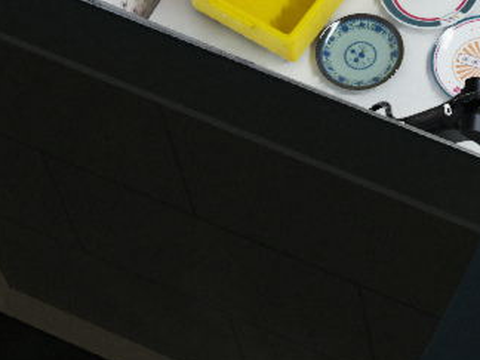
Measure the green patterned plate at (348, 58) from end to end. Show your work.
Physical span ≈ 15.3 cm
Edge pixels: (315, 51), (404, 51)
Span in pixels = 404 − 315 = 89 px
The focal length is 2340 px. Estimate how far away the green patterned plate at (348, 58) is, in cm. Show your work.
Distance from the camera = focal length × physical span / span in pixels = 2340 × 15.3 / 89 = 402.3 cm
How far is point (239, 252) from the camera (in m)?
3.268
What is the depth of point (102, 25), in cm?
305.0
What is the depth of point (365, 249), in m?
3.041
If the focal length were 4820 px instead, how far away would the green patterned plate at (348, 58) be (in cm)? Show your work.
Distance from the camera = focal length × physical span / span in pixels = 4820 × 15.3 / 89 = 828.6 cm
